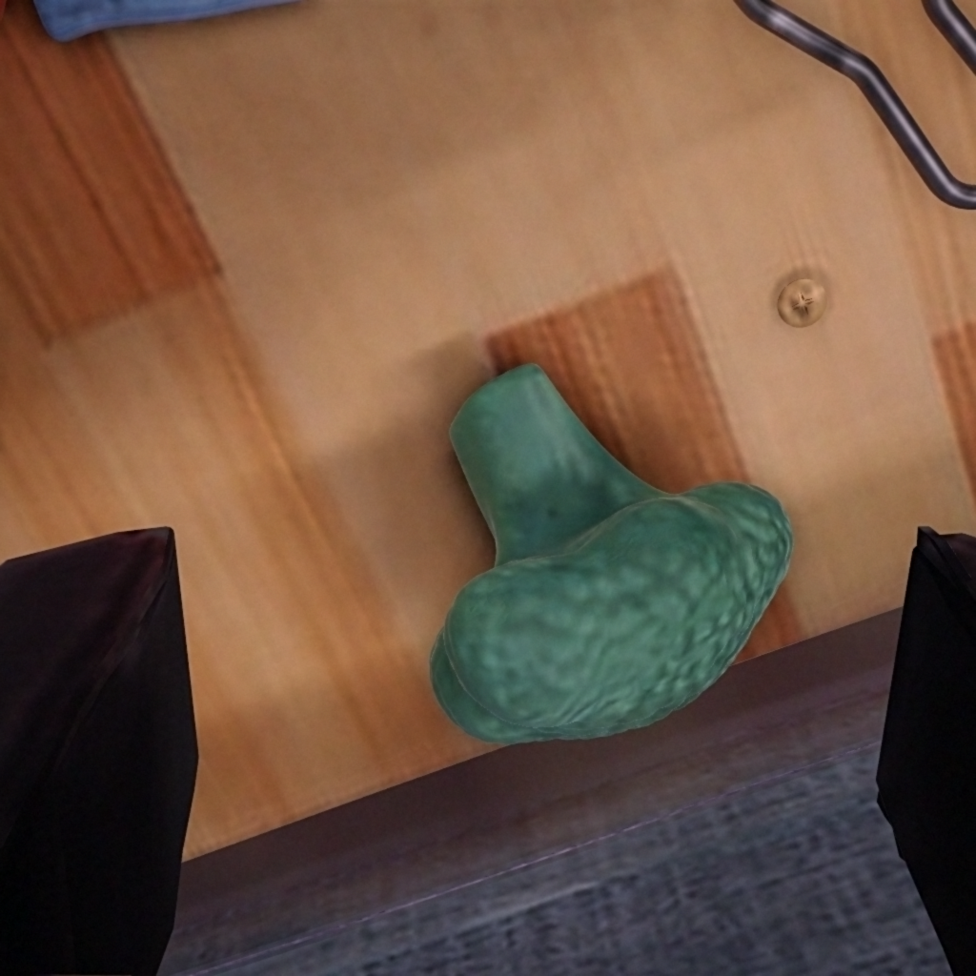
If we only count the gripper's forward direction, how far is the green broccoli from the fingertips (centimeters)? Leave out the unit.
4.3
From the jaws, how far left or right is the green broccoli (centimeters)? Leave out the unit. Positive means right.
+1.3
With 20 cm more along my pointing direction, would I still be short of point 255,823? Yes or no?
No
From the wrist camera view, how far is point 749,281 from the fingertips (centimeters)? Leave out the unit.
9.4
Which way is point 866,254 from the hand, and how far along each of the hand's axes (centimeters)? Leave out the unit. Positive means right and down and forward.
[+5.0, -1.9, +8.7]
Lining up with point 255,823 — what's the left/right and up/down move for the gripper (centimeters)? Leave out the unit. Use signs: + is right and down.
[-4.5, +8.0]
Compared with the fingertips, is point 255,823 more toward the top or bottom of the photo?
Bottom
